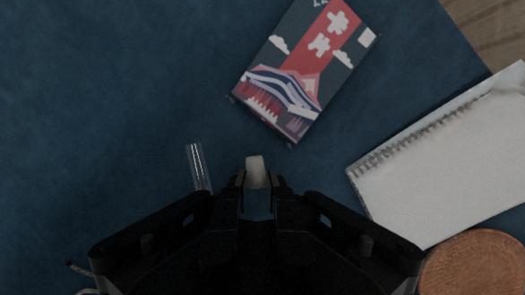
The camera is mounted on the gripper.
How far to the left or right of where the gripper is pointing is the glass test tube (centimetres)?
Left by 7.5 cm.
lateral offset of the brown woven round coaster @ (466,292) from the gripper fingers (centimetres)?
Right by 30.0 cm.
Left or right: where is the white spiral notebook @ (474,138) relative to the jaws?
Right.
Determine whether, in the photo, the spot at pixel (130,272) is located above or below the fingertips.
Below.
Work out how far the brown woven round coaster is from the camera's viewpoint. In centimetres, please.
24.3 cm.
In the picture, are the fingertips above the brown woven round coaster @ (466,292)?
Yes.
